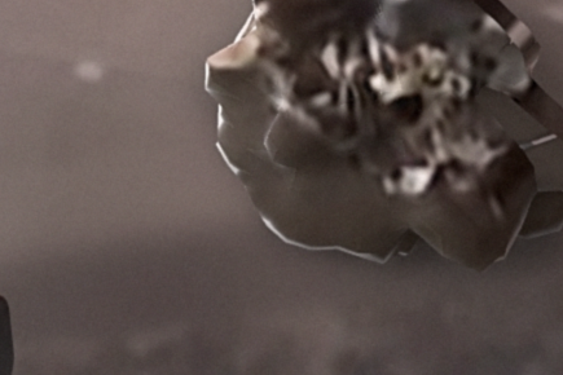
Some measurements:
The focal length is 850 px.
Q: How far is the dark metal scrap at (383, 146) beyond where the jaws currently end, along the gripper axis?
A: roughly 12.3 cm
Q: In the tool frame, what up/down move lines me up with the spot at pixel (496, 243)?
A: 3.1 cm down
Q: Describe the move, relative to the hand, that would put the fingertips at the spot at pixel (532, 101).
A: 5.3 cm to the right, 0.2 cm up and 12.1 cm forward
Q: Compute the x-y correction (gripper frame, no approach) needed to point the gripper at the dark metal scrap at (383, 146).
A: 1.5 cm to the right and 1.1 cm down
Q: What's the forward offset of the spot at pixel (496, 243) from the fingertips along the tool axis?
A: roughly 10.5 cm
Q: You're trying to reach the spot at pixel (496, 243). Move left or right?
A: right
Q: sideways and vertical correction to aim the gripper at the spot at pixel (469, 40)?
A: 3.4 cm to the right and 1.9 cm up
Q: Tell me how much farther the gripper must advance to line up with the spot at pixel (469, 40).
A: roughly 11.4 cm
